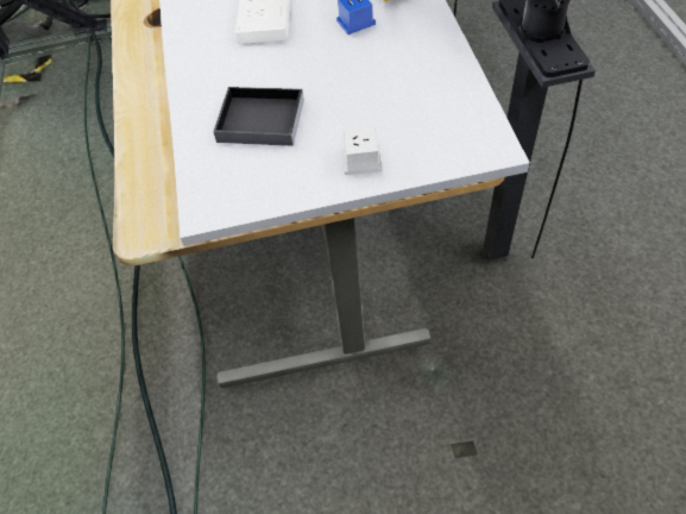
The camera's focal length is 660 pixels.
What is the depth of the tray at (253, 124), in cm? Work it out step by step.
Physical size ≈ 12.4 cm
Edges: (218, 113), (299, 117)
Apparent size = √((299 − 218)² + (117 − 113)²) = 81 px
Distance from the camera = focal length × physical size / apparent size = 660 × 12.4 / 81 = 101.0 cm
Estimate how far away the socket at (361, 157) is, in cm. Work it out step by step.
Physical size ≈ 6.1 cm
Edges: (358, 129), (363, 173)
Apparent size = √((363 − 358)² + (173 − 129)²) = 44 px
Distance from the camera = focal length × physical size / apparent size = 660 × 6.1 / 44 = 91.5 cm
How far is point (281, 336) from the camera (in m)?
1.48
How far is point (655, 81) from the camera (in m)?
1.81
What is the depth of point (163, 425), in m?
1.38
